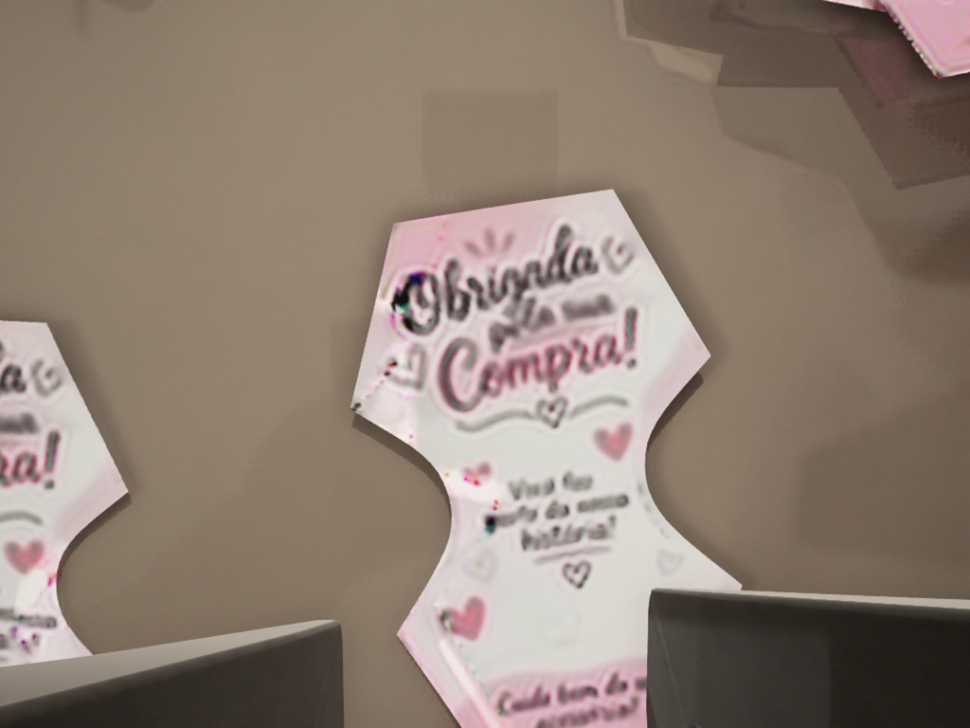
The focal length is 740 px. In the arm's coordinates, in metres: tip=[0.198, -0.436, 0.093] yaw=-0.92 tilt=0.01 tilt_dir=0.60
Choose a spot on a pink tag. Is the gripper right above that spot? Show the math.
Pink tag: pixel (503, 337)
Spot straight below the gripper: (492, 549)
Error right in the picture ≈ 0.001 m
Error up in the picture ≈ 0.032 m
Picture right, in the arm's axes = (cos(yaw), sin(yaw)) = (cos(-0.92), sin(-0.92)) = (0.606, -0.796)
Picture up, in the arm's axes = (-sin(yaw), cos(yaw)) = (0.796, 0.606)
Move = error right × picture right + error up × picture up = 0.001 × (0.606, -0.796) + 0.032 × (0.796, 0.606) = (0.026, 0.019) m
New position = tip + move = (0.198, -0.436) + (0.026, 0.019) = (0.224, -0.417) m
Distance to move = √(0.026² + 0.019²) = 0.032 m
Lined up (within 0.02 m)? 0.032 ≥ 0.02, so no
